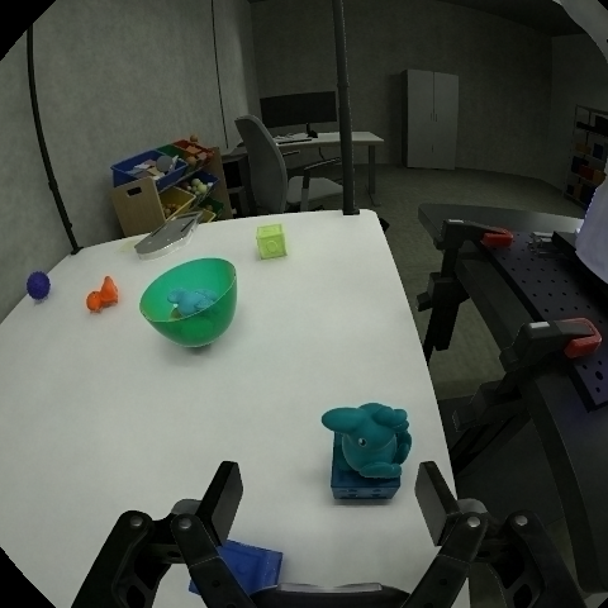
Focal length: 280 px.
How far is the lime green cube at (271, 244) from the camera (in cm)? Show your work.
Real size ~ 7.0 cm
Edge pixels: (268, 225), (274, 258)
Size in pixels = sqrt((274 - 268)**2 + (258 - 225)**2) = 34 px
Depth = focal length * real size / size in pixels = 280 * 7.0 / 34 = 57.6 cm
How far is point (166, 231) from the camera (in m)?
0.721
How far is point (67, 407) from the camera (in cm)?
28.2
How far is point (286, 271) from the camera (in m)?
0.521
